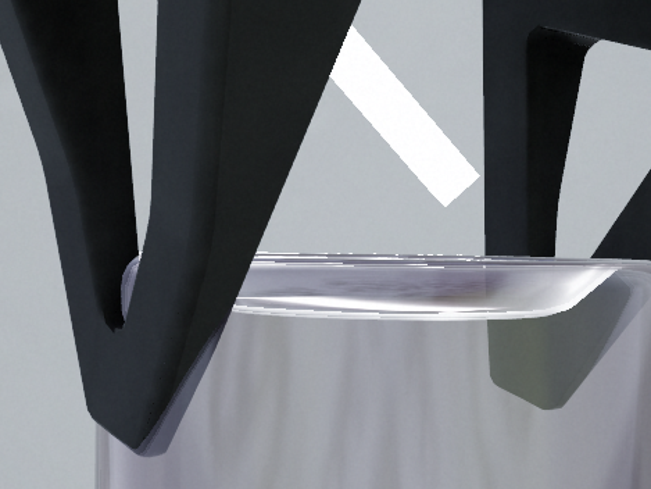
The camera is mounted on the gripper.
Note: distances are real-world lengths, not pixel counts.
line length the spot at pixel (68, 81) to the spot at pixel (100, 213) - 0.016 m.
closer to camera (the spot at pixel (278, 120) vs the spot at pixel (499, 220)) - The spot at pixel (278, 120).
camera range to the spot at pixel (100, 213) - 0.156 m.
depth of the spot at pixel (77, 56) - 0.155 m.
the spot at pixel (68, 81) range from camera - 0.154 m.
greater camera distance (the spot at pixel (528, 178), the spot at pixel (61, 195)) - The spot at pixel (528, 178).
